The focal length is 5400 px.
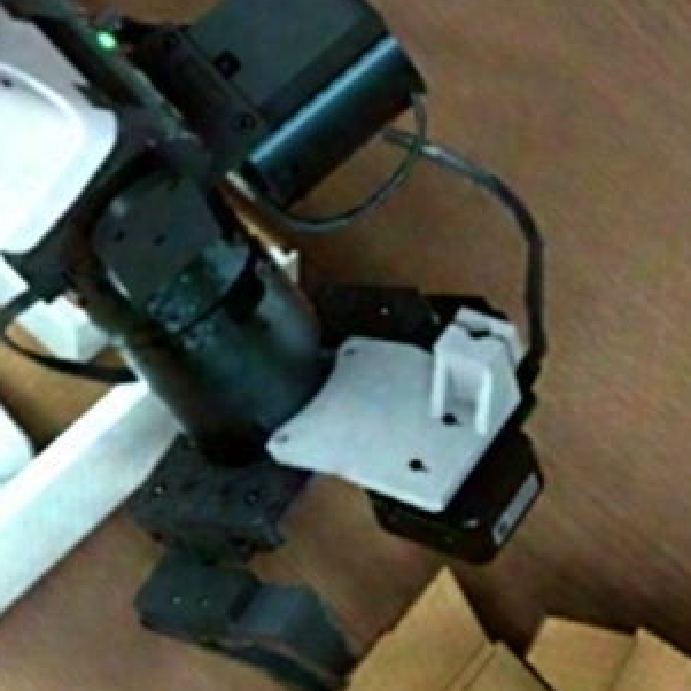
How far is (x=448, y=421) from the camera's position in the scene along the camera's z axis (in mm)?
1665

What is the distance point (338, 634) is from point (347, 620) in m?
0.093

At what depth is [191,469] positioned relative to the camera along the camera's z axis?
67.64 inches

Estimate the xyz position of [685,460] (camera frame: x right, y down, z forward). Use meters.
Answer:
(0.115, 0.039, 1.835)

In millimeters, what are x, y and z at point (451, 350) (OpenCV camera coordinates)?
(32, 1, 1651)

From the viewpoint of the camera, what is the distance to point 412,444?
65.43 inches

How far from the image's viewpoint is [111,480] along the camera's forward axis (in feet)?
5.924

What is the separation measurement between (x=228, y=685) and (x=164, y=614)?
8.2 cm

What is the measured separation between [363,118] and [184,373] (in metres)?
0.097

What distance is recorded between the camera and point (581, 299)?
186.7 centimetres

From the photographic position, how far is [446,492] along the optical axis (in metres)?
1.648

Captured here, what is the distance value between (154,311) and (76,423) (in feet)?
0.392

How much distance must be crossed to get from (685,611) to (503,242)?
156 mm

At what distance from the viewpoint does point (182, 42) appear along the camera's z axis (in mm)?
1650

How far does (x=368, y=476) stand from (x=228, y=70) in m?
0.132

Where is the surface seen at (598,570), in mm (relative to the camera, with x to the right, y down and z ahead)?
(85, 76, 1813)

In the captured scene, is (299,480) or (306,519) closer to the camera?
(299,480)

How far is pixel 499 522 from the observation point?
5.444 ft

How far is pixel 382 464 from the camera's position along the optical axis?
1659 mm
